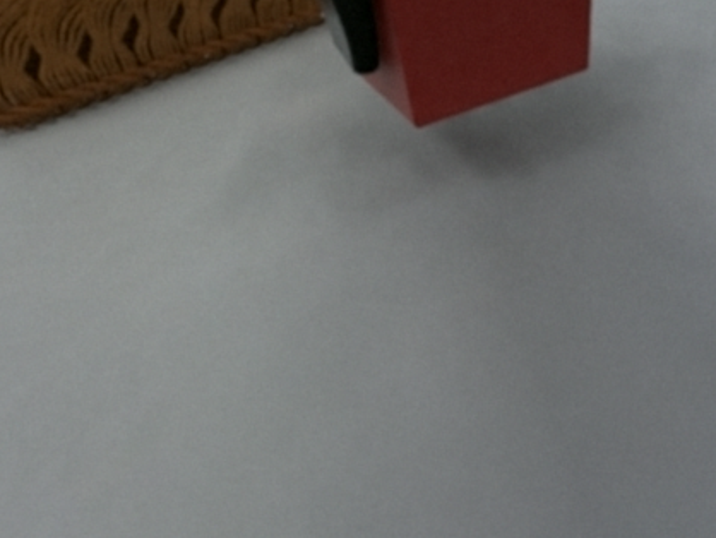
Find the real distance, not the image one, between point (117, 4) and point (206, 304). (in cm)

21.3

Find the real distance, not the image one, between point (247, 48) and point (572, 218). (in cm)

26.3

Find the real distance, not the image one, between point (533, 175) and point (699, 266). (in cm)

4.6

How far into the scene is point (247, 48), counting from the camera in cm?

29.6

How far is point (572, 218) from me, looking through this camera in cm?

9.9

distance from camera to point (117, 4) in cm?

24.2

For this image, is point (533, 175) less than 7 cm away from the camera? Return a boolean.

False

